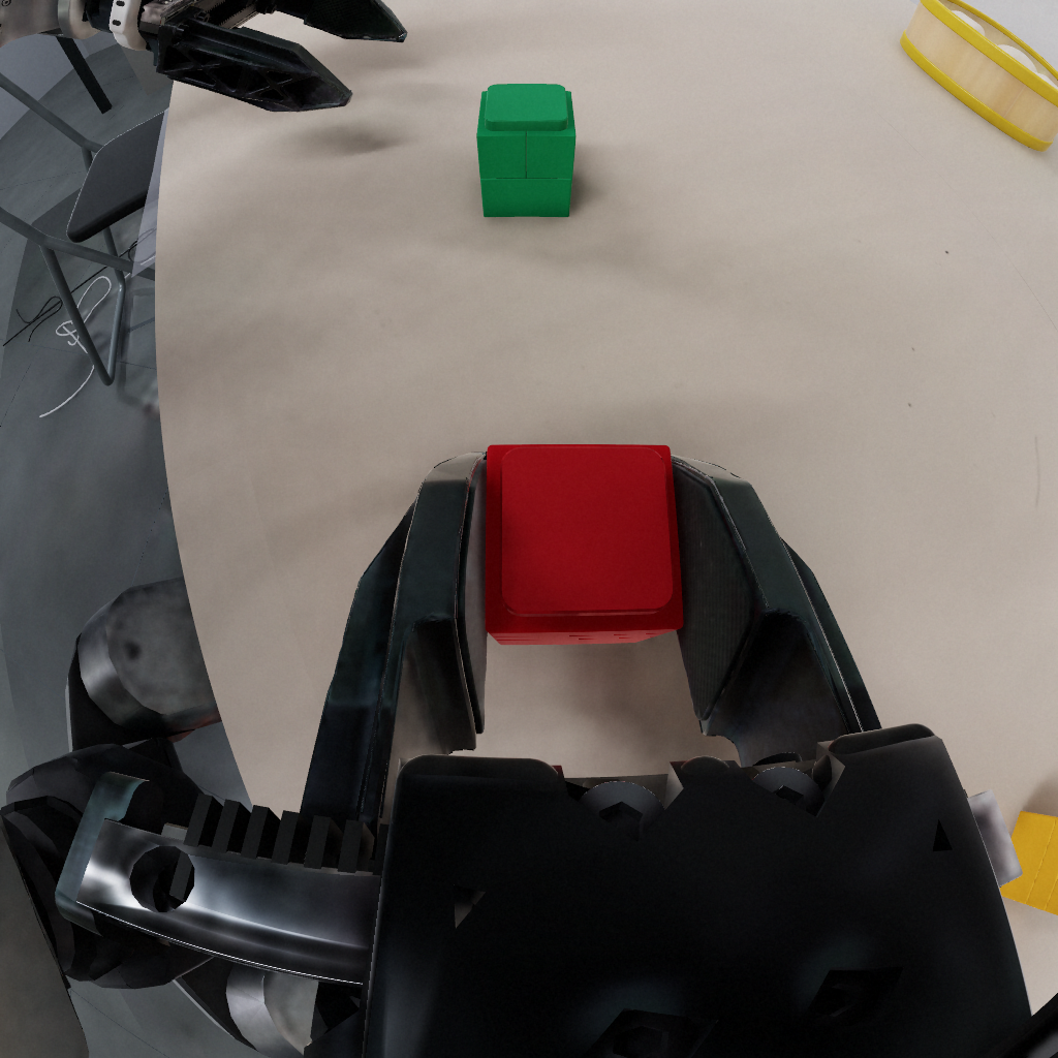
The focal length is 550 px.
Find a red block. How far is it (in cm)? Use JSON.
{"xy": [560, 580], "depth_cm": 8.2}
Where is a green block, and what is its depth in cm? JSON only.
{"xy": [526, 159], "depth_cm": 15.4}
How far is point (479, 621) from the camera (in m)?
0.078
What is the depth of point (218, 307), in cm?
17.2
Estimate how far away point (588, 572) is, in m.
0.082
